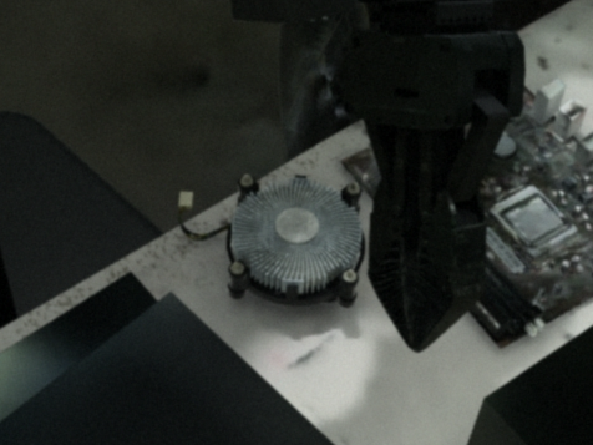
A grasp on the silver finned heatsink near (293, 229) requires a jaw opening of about 0.09 m.
